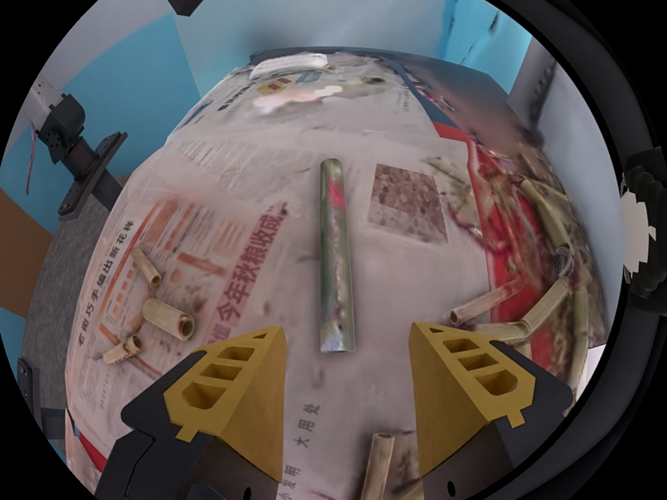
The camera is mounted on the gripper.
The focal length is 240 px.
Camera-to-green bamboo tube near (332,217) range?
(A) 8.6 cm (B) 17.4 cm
(B) 17.4 cm
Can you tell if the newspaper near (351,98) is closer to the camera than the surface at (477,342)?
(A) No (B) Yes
(A) No
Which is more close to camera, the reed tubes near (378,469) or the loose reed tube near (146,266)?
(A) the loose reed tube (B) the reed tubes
(B) the reed tubes
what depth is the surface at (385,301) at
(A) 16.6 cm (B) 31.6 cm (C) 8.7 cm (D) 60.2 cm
(A) 16.6 cm
